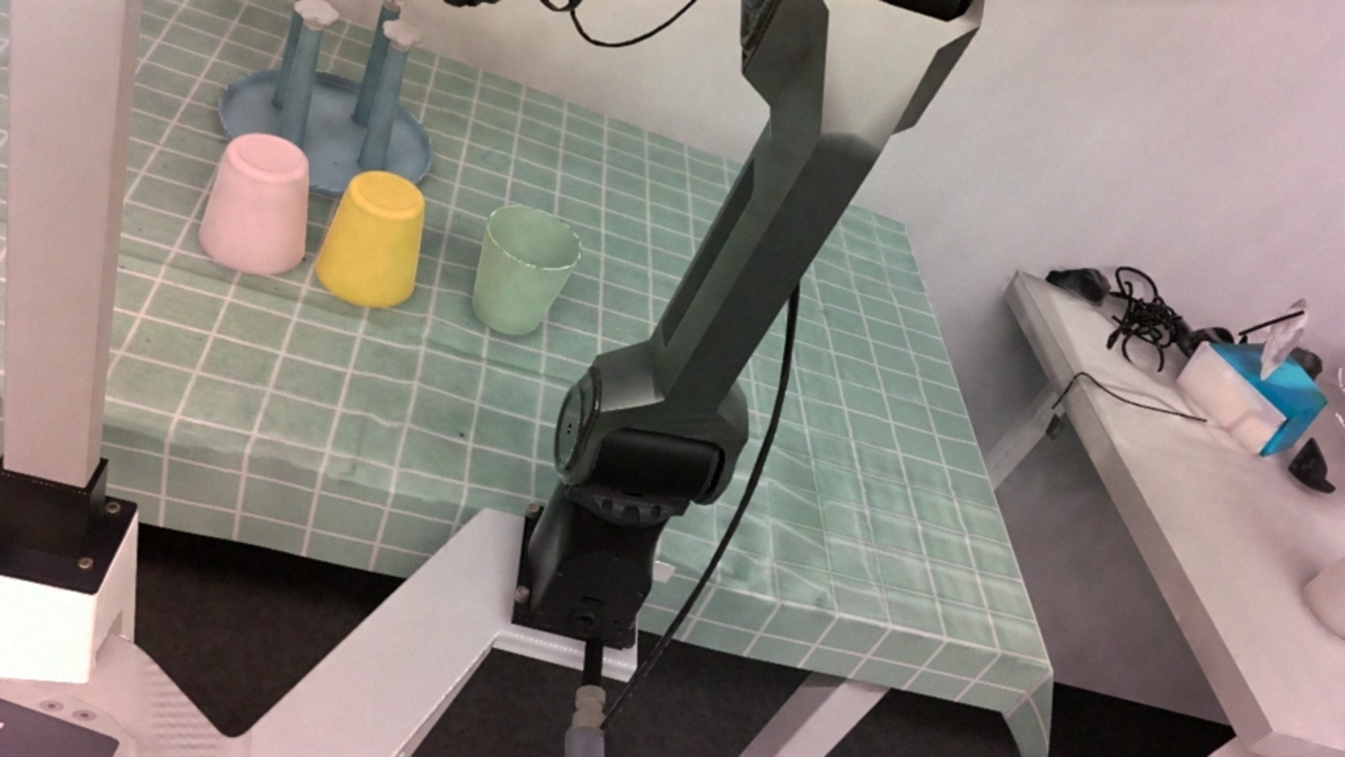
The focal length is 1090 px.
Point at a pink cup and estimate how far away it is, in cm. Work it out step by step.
Position in the image: (265, 164)
Opposite edges: (242, 271), (283, 139)
Size in the image = √((283 - 242)² + (271 - 139)²) = 138 px
True size ≈ 10.2 cm
Depth = focal length · true size / size in the image = 1090 · 10.2 / 138 = 80.6 cm
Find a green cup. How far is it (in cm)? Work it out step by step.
Position in the image: (532, 237)
Opposite edges: (489, 328), (546, 213)
Size in the image = √((546 - 489)² + (328 - 213)²) = 128 px
True size ≈ 10.3 cm
Depth = focal length · true size / size in the image = 1090 · 10.3 / 128 = 87.7 cm
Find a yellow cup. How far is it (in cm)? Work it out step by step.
Position in the image: (373, 258)
Opposite edges: (353, 303), (404, 178)
Size in the image = √((404 - 353)² + (303 - 178)²) = 135 px
True size ≈ 10.2 cm
Depth = focal length · true size / size in the image = 1090 · 10.2 / 135 = 82.4 cm
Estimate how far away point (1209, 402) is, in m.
1.263
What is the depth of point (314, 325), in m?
0.799
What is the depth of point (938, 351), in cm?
111.6
